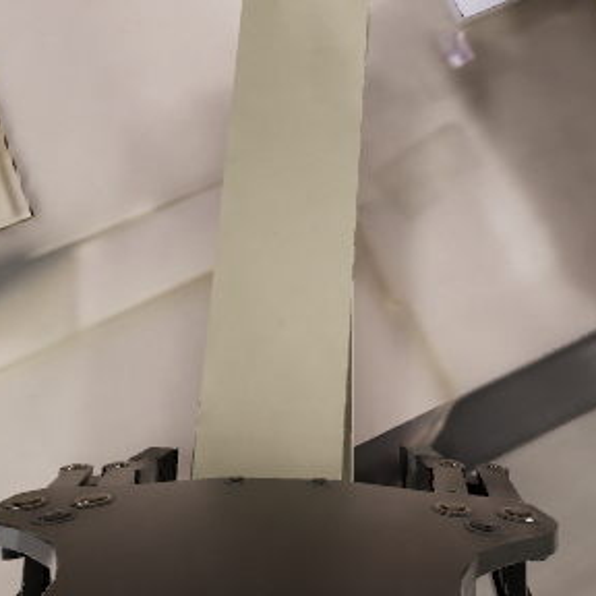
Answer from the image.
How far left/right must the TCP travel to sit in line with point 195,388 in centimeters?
left 3.4
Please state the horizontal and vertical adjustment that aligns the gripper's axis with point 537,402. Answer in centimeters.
right 8.7; up 2.1
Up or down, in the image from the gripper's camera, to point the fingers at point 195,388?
up
